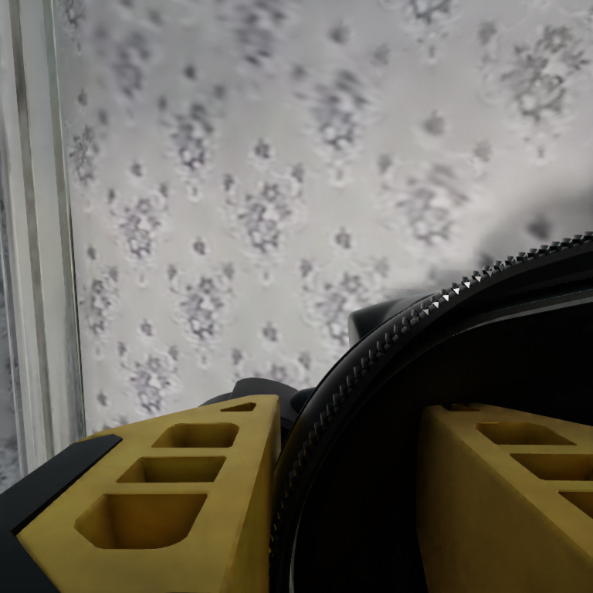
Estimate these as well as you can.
Q1. How far into the scene is point (103, 378), counting from the camera? Measure in millimetres.
A1. 420

Q2. the depth at point (528, 332)? Measure in millimetres.
A2. 77

Q3. What's the range from the camera to point (454, 501)? Measure in millimetres.
A3. 67

Q4. Find the depth of point (265, 71). Measure in millimetres.
A4. 329

Q5. Looking at this photo, is point (581, 95) farther from the camera than point (482, 411)? Answer yes or no.
A5. Yes

Q6. How far does point (42, 48) lie from the point of view of this shot? Measure in millimetres.
A6. 396

